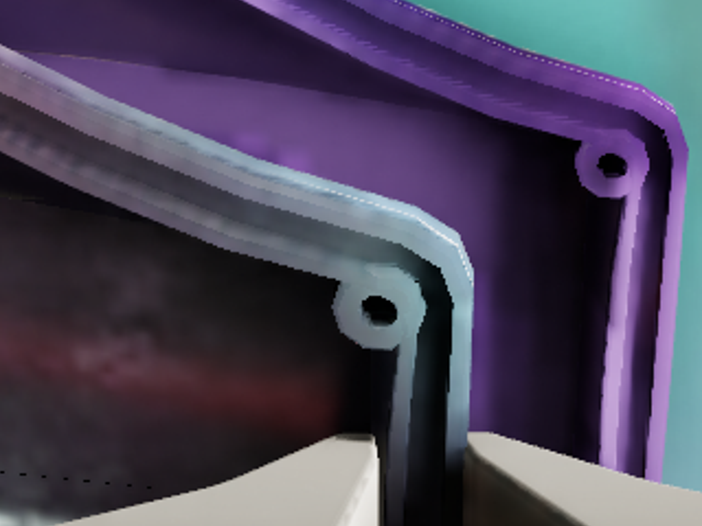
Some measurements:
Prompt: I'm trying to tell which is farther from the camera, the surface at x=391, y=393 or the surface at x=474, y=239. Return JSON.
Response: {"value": "surface at x=474, y=239"}

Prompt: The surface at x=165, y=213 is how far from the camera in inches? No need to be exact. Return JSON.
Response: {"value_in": 4}

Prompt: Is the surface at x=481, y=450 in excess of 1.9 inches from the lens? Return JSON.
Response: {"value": true}

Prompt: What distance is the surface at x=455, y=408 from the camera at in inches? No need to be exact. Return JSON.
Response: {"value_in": 4}

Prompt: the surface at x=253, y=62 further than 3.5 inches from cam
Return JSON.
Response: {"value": true}

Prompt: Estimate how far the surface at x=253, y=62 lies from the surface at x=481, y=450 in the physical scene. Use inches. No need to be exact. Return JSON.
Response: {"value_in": 2}

